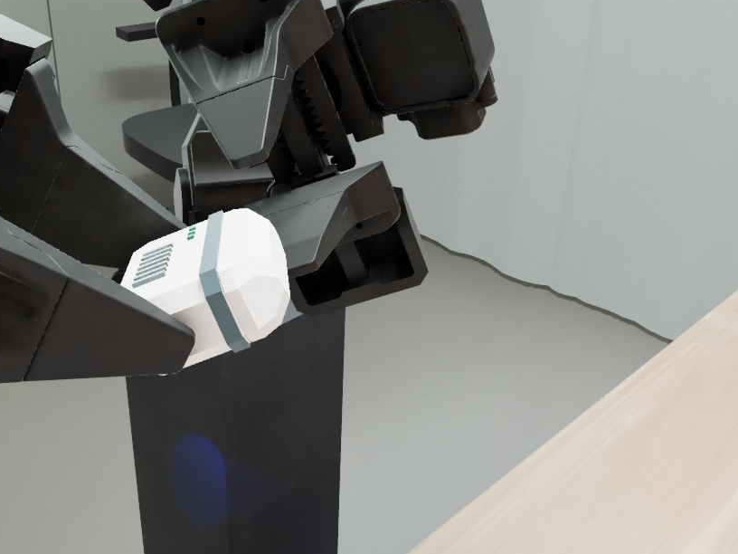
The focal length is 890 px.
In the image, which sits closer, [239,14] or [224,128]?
[224,128]

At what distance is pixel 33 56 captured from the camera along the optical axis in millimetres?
278

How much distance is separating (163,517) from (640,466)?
46.7cm

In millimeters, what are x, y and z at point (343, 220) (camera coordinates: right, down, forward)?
(-10, -21, 330)

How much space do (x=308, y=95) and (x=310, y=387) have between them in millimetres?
463

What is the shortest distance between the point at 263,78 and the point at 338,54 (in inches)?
2.70

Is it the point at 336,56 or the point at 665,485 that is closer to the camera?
the point at 336,56

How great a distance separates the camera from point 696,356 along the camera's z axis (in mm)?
703

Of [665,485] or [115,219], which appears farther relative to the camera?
[665,485]

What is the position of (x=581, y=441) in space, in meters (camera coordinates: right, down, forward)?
(0.142, 0.110, 0.604)

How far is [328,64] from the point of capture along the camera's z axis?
13.98 inches

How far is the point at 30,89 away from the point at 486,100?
7.39 inches

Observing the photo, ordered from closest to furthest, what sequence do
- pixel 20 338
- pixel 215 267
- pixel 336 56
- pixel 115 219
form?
pixel 20 338
pixel 215 267
pixel 115 219
pixel 336 56

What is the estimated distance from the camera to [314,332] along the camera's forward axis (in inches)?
29.84

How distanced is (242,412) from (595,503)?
298 millimetres

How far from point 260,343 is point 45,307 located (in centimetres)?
51.9

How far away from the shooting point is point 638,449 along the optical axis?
0.60m

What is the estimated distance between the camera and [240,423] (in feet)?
2.38

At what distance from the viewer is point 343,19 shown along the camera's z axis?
35.0 cm

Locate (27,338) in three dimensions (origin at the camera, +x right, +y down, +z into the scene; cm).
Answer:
(-7.6, 1.4, 19.5)

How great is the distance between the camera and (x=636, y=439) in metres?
0.61

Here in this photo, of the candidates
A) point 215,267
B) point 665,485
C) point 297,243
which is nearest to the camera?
point 215,267

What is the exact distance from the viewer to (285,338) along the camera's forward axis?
28.79 inches
